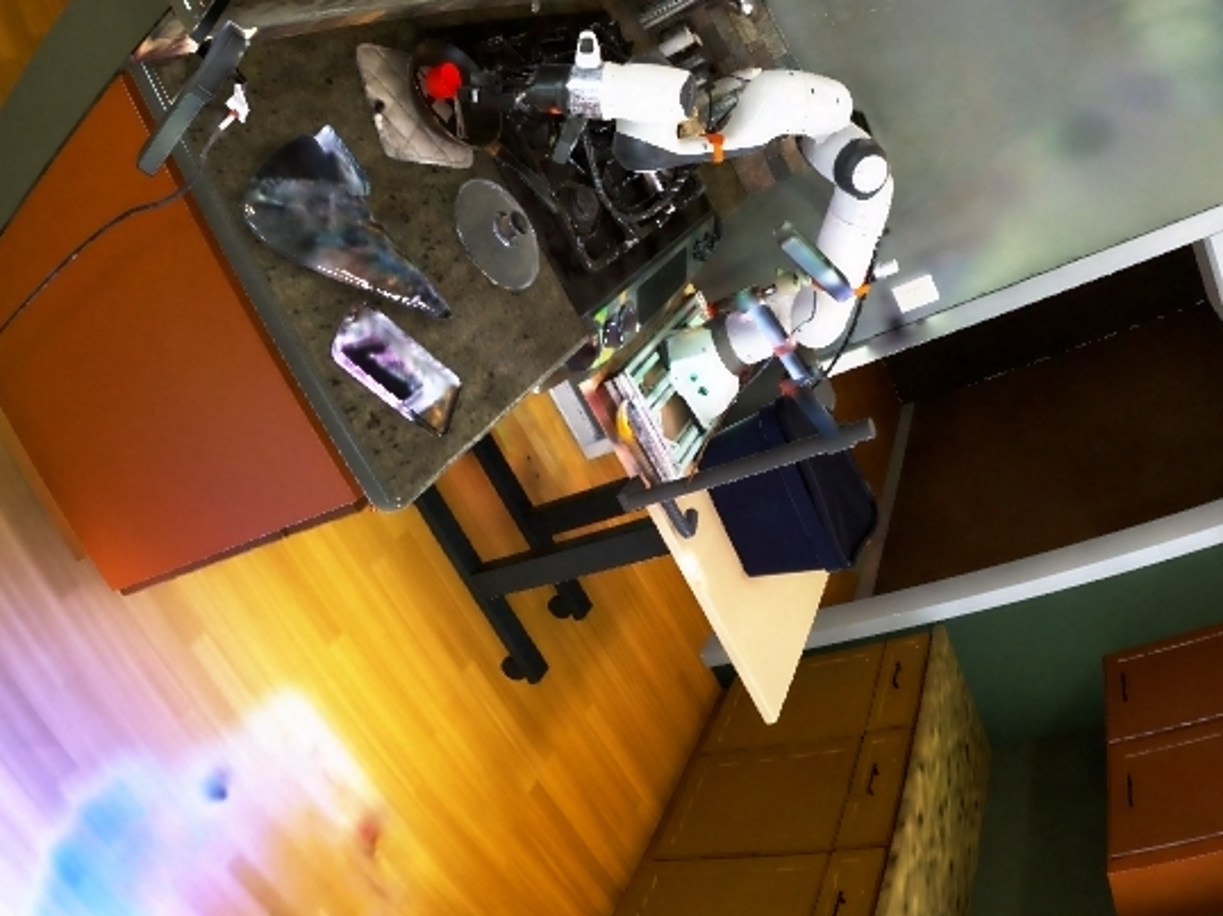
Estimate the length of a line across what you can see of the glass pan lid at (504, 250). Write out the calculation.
True span ≈ 19.4 cm
Endpoints: (468, 179), (524, 290)
Span in pixels = √((524 − 468)² + (290 − 179)²) = 124 px
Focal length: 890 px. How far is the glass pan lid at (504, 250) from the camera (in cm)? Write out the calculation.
Distance from the camera = focal length × true span / span in pixels = 890 × 19.4 / 124 = 139.2 cm
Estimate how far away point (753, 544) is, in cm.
184.8
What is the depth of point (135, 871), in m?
1.38
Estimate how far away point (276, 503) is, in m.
1.11
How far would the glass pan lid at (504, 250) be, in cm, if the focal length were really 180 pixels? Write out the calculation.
Distance from the camera = focal length × true span / span in pixels = 180 × 19.4 / 124 = 28.2 cm
